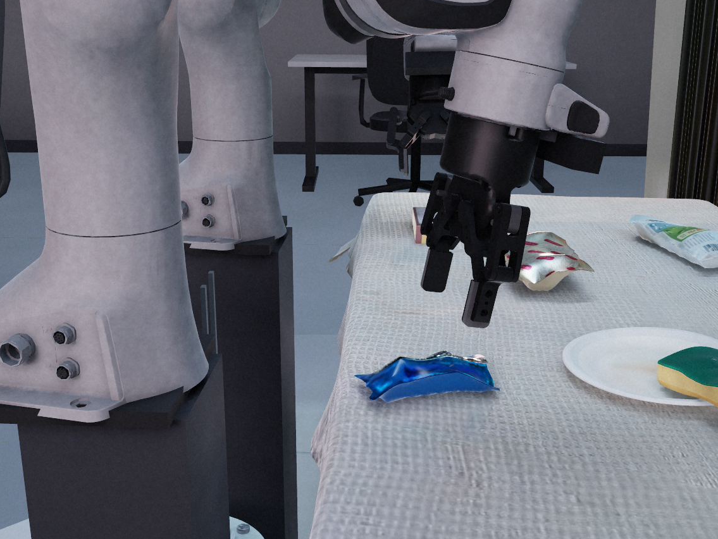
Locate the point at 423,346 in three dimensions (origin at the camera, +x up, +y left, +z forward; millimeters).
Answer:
(-77, -64, 855)

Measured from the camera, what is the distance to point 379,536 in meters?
0.547

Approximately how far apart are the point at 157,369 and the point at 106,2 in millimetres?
297

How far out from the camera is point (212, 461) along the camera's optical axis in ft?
2.644

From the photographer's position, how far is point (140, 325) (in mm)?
702

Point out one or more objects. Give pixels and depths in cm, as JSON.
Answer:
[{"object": "foil packet", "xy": [554, 257], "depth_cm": 100.6}, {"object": "blue plastic packet", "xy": [393, 379], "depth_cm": 71.9}]

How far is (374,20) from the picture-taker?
2.255 feet

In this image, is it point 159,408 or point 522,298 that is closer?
point 159,408

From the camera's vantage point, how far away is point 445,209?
2.378ft

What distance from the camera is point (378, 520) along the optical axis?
565 millimetres

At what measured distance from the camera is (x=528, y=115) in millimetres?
658

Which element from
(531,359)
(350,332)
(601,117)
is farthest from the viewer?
(350,332)

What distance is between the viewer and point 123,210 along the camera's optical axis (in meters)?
0.678

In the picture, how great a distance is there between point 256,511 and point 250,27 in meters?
0.702

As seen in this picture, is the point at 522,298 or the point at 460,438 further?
the point at 522,298

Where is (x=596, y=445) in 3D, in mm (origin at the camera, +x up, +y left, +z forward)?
(-135, -182, 660)

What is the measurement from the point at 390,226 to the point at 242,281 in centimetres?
25.2

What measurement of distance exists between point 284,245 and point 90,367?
22.30 inches
